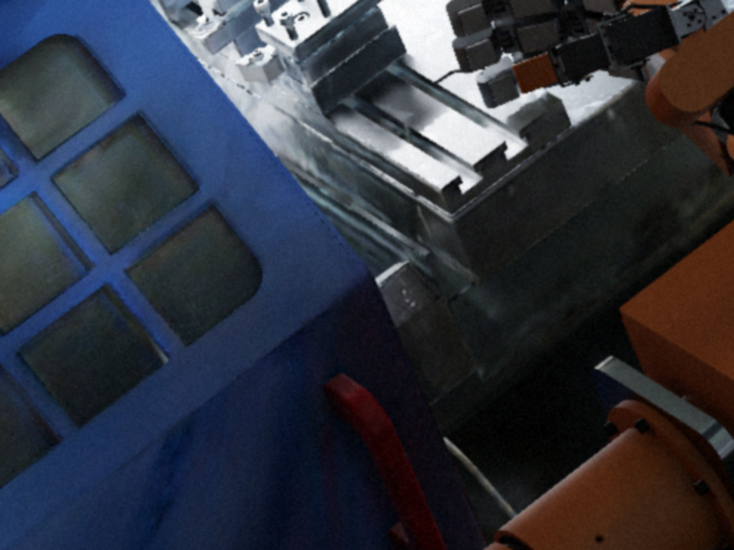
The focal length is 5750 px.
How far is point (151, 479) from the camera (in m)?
4.336
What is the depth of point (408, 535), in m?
4.441
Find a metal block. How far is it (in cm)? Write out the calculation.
Position in the image: (341, 57)
Edge pixels: (287, 1), (355, 91)
Size in pixels = √((355 - 287)² + (91 - 1)²) = 113 px
Real size ≈ 9.6 cm
Distance = focal length × real size / size in pixels = 5750 × 9.6 / 113 = 488.5 cm
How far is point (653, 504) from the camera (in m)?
3.980
